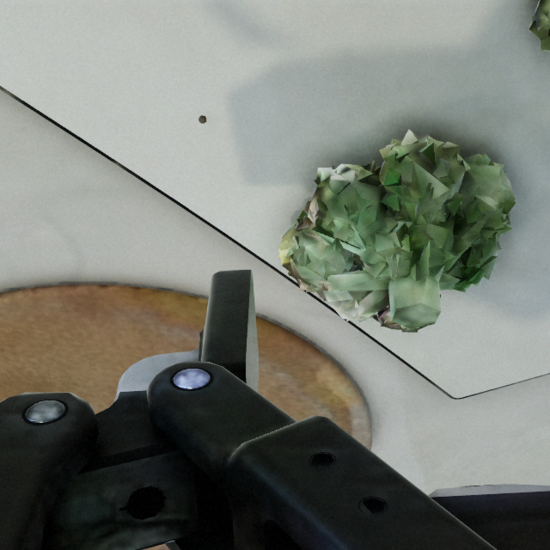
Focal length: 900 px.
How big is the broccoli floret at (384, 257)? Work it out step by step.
Physical span ≈ 5.3 cm
Opposite edges: (350, 320), (448, 141)
Apparent span = √((448 - 350)² + (320 - 141)²) = 204 px
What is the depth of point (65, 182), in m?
0.241
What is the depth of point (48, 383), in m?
0.303
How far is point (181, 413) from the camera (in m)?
0.111
